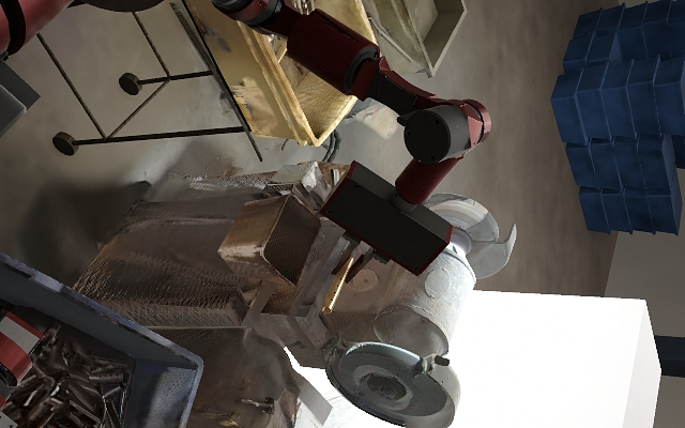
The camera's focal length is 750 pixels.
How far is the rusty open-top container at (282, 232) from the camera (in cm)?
164.0
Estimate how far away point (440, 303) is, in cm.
151.6
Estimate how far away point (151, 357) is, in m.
1.15
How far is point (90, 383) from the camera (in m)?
1.08
